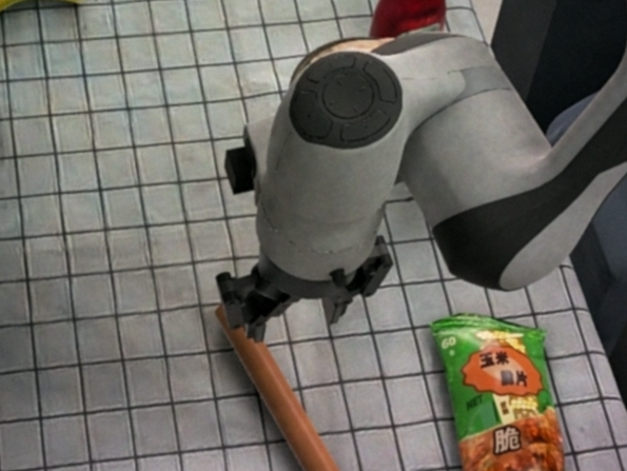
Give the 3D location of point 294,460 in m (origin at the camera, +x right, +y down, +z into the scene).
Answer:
(-0.016, 0.194, 1.341)

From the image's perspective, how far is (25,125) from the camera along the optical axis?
4.982 feet

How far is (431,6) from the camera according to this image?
1524 mm

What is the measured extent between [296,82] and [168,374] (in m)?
0.465

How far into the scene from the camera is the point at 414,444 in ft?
4.453

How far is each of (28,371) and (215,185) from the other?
10.37 inches

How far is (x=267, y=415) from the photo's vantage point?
136.3 cm

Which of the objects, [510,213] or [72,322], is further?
[72,322]

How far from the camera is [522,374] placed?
1.369 meters

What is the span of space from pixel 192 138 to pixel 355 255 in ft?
1.565

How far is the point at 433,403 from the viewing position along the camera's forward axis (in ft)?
4.538

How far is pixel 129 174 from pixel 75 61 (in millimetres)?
151

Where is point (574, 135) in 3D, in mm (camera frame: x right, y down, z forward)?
(162, -62, 969)

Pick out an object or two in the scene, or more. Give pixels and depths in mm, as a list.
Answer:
- reddish-brown rod (307, 444): 1321 mm

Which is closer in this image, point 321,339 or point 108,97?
point 321,339

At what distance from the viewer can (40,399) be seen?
4.435 ft

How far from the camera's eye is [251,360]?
1.365 meters

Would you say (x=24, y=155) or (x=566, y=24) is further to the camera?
(x=566, y=24)
